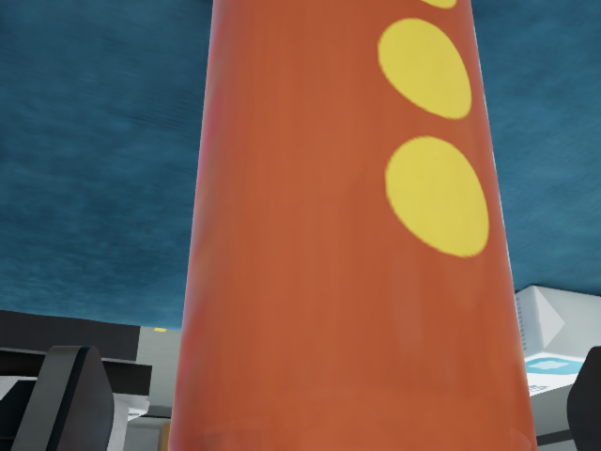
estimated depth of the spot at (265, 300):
9cm
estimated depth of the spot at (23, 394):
10cm
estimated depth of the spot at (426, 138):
10cm
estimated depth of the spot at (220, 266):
10cm
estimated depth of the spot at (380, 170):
10cm
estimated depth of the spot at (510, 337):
10cm
